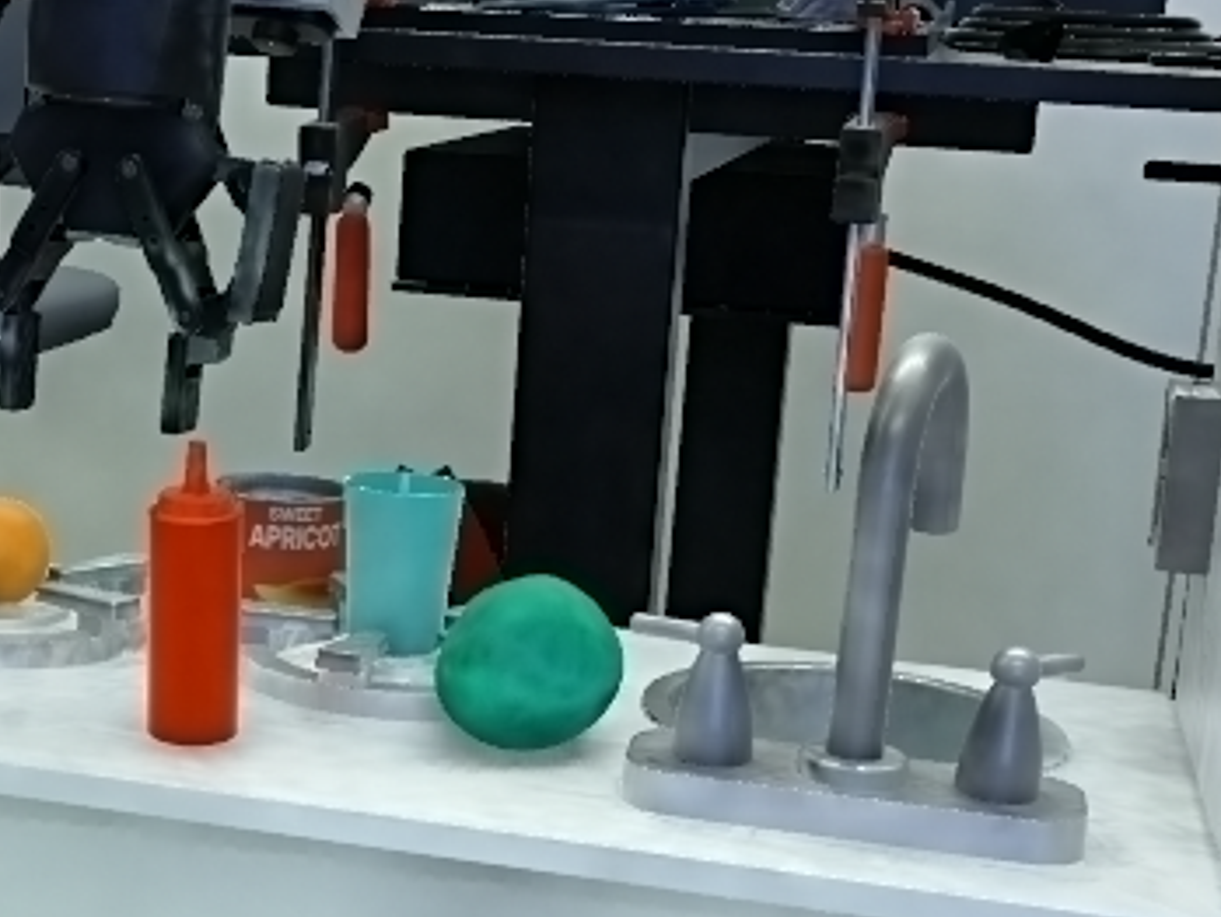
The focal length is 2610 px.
the orange ball at pixel (5, 568)-the faucet handle at pixel (701, 740) closer to camera ... The faucet handle.
measured distance the green ball at pixel (512, 652) to the orange ball at pixel (5, 568) ... 9in.
